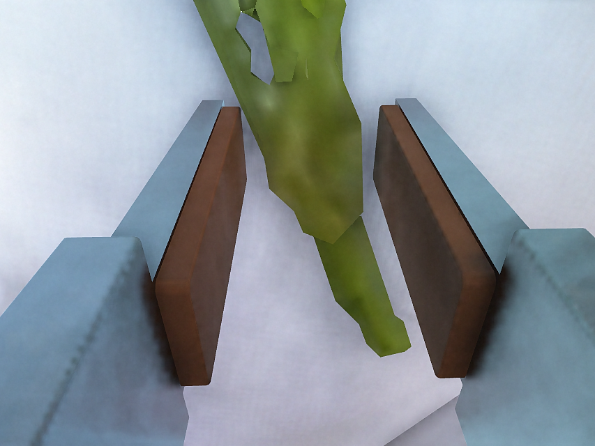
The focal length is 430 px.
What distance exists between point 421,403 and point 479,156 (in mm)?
78

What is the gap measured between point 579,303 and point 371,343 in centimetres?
7.6

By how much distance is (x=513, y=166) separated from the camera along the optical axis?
0.096 meters

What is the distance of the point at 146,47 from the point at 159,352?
62 mm

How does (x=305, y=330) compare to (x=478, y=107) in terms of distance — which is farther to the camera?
(x=305, y=330)

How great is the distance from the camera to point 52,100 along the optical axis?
8.4cm

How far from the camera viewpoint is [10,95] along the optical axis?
0.083m

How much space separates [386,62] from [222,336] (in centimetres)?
7.7

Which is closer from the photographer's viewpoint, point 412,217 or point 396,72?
point 412,217

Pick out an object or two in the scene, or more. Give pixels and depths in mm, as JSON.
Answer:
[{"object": "green leafy stalk", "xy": [289, 120], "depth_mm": 72}]

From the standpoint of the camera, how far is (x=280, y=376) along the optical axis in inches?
4.78

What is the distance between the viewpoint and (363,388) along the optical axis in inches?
4.96

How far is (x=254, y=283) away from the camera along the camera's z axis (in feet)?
0.349

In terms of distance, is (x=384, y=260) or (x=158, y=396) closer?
(x=158, y=396)

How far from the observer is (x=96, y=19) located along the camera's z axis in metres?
0.078

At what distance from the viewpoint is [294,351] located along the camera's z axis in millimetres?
118

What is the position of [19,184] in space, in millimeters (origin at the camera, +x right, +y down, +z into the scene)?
(-57, -8, 91)

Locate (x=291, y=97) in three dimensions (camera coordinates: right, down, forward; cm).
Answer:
(-0.1, -2.0, 6.9)
